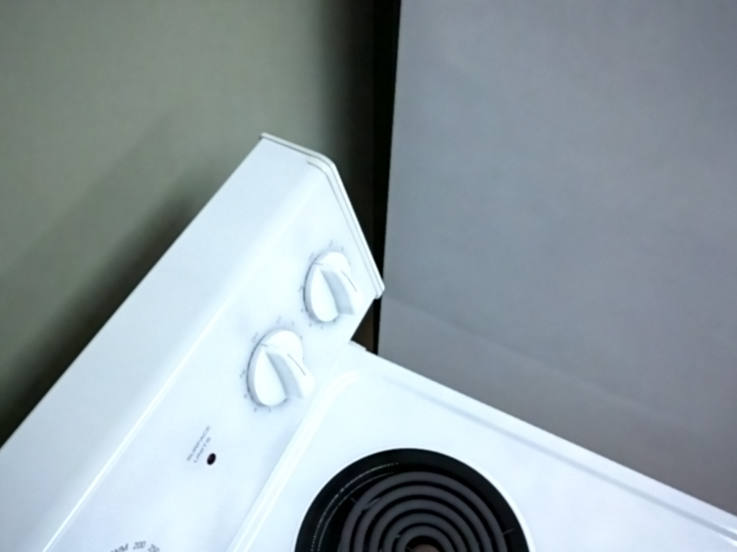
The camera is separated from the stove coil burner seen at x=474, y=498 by 55.9 cm.
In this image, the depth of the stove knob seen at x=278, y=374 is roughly 42.1 cm.
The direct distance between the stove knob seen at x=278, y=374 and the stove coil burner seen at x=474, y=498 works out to 23.6 cm.
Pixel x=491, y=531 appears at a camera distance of 56.3 cm.
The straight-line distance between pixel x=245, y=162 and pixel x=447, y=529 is 33.4 cm.
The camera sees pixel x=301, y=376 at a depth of 41.8 cm.
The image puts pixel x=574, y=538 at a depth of 55.3 cm.
